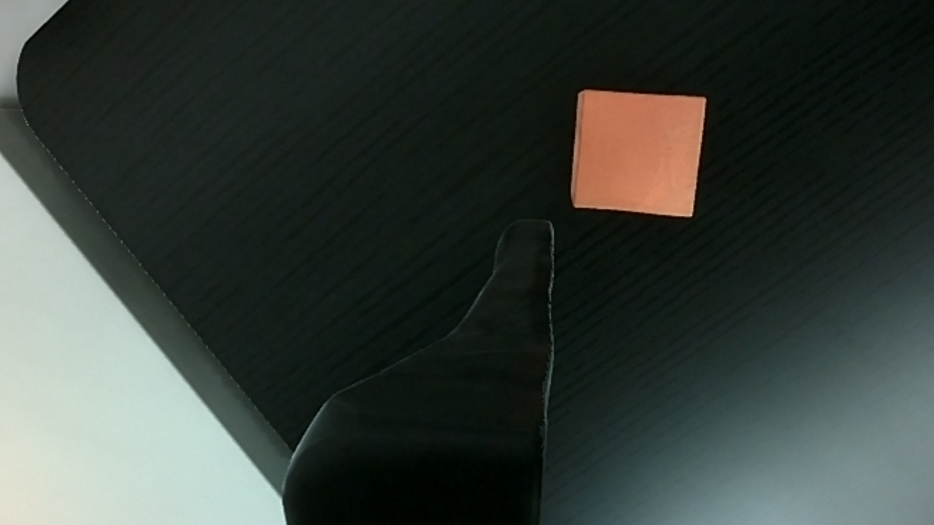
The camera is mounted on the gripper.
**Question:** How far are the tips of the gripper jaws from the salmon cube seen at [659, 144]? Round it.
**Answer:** 0.06 m

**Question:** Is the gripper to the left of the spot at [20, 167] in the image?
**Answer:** no

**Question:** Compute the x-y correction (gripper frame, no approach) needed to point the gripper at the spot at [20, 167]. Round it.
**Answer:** left by 0.23 m, down by 0.03 m

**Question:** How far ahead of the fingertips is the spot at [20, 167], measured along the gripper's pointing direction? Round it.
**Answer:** 0.09 m

